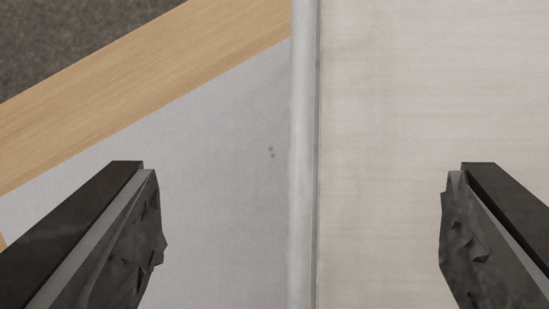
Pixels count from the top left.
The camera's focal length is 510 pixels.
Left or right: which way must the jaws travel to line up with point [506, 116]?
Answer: right
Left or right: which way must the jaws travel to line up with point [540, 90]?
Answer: right
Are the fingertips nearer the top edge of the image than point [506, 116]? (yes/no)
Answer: no
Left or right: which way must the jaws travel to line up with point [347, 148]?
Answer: right
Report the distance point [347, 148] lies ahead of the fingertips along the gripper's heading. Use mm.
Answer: 67 millimetres
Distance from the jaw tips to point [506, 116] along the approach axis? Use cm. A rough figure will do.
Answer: 7 centimetres
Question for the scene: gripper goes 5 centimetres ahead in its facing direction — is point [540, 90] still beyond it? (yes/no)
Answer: yes
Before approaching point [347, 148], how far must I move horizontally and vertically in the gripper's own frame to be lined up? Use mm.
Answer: 13 millimetres right, 13 millimetres down
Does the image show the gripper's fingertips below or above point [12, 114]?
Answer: below
